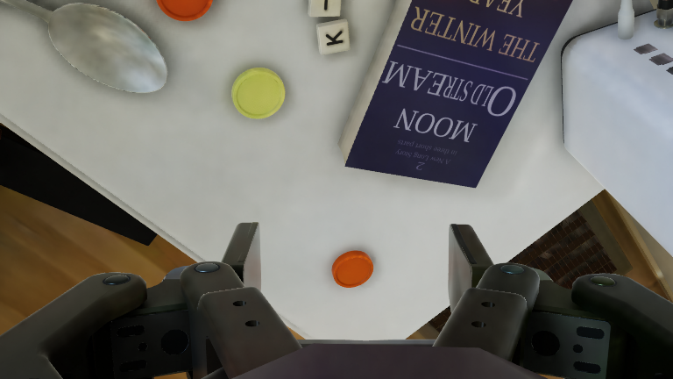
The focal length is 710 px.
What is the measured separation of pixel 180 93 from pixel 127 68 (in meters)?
0.038

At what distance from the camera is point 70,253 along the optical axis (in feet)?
3.963

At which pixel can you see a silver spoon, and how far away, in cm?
(124, 62), 41.0 cm

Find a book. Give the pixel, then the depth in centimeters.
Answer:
[442,65], 44.2 centimeters

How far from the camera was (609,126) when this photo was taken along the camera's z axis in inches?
17.96

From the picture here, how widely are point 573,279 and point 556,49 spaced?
123.3 cm

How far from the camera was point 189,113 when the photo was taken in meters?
0.447

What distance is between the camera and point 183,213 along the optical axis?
0.487 meters

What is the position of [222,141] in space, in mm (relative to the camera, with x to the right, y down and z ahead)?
(-74, -31, 464)

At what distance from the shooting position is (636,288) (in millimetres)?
147

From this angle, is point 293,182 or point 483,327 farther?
point 293,182

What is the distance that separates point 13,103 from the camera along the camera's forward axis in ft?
1.360

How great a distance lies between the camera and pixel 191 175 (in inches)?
18.57

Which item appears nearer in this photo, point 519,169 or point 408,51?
point 408,51

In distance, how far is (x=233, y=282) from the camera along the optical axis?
149 millimetres

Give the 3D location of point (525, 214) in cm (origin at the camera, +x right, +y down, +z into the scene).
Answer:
(15.1, 2.0, 57.2)

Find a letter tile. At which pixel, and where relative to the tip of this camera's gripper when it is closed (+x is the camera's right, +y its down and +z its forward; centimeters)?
(336, 32), offset (-0.5, -11.4, 22.9)

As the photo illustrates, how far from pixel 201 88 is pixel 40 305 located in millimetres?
957

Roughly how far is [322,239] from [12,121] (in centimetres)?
22.5

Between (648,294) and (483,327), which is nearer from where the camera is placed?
(483,327)
